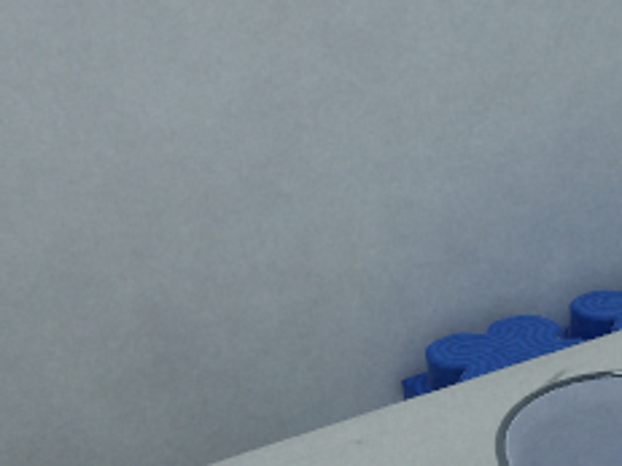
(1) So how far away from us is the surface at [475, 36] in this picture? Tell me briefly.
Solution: Depth: 663 mm.
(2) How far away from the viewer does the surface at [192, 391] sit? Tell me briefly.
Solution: 656 mm from the camera.
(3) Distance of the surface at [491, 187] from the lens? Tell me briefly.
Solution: Roughly 702 mm from the viewpoint.
